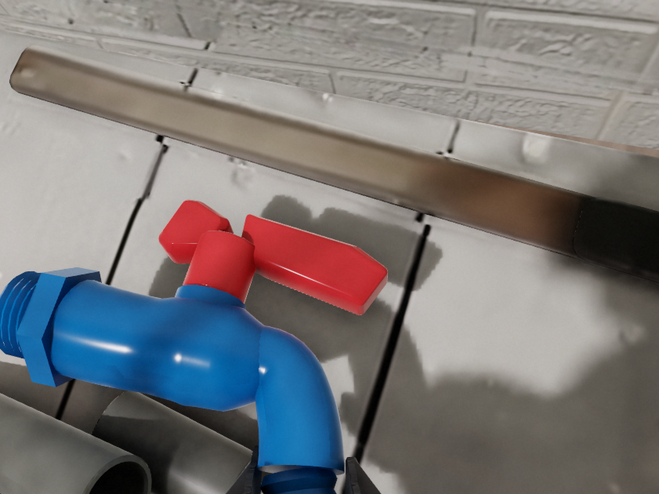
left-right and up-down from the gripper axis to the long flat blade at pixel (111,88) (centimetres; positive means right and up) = (-6.4, 8.4)
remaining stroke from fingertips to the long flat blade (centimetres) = 9.4
